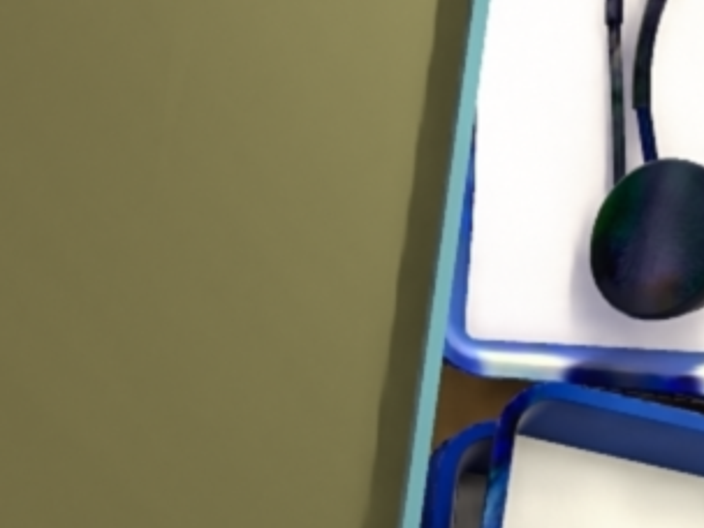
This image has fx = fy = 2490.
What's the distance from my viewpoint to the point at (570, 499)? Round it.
around 98 cm
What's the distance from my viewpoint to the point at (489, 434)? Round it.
around 100 cm
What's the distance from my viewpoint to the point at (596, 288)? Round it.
around 104 cm
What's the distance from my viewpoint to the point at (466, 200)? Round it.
around 104 cm
